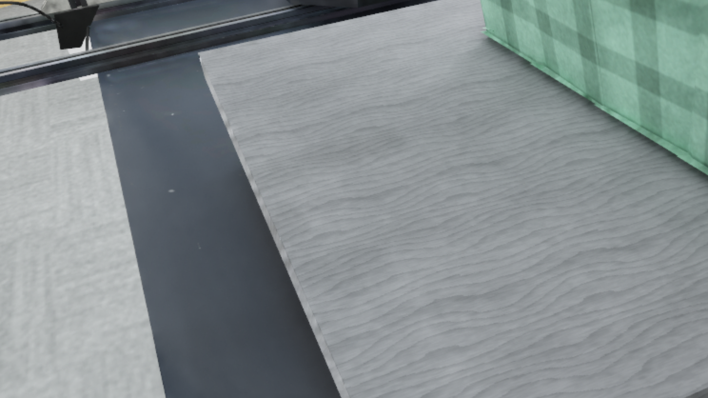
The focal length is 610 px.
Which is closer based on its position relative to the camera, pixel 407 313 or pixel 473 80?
pixel 407 313

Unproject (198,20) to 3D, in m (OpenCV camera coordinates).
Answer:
(-0.192, -0.220, 0.772)

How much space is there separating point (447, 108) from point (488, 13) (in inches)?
3.78

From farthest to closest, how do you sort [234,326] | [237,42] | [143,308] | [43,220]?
[43,220]
[143,308]
[237,42]
[234,326]

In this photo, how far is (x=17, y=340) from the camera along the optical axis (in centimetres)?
139.4

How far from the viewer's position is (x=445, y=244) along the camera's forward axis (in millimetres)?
256

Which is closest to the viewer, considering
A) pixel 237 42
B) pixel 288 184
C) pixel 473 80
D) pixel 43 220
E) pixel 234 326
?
pixel 288 184

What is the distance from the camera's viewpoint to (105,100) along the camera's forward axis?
608mm

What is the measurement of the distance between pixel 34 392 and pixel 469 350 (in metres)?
1.310

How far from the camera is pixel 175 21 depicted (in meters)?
0.777

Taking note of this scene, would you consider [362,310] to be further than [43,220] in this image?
No

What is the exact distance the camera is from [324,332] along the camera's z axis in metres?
0.223

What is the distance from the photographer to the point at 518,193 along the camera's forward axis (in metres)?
0.280

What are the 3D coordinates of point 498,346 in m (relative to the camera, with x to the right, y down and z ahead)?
(0.050, 0.051, 0.210)

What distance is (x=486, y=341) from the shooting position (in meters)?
0.212

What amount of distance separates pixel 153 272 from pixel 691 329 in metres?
0.306

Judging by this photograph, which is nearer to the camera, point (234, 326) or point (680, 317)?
point (680, 317)

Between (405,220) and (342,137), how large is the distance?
0.273 feet

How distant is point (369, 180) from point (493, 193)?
0.198 feet

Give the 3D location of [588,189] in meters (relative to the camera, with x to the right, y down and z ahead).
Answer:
(0.108, -0.005, 0.277)

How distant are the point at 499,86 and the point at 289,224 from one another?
16.7 centimetres

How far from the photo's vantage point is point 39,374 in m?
1.305

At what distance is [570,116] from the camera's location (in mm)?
331
